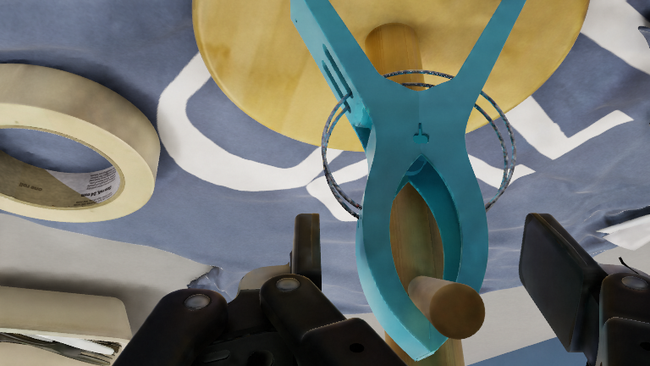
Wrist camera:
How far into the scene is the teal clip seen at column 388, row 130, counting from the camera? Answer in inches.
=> 6
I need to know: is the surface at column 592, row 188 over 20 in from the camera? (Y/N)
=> N
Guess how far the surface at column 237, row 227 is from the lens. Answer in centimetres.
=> 41
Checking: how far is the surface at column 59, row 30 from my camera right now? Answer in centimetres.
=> 25
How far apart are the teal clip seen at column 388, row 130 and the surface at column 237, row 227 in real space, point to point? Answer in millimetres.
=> 265
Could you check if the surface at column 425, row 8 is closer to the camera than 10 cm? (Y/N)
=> N
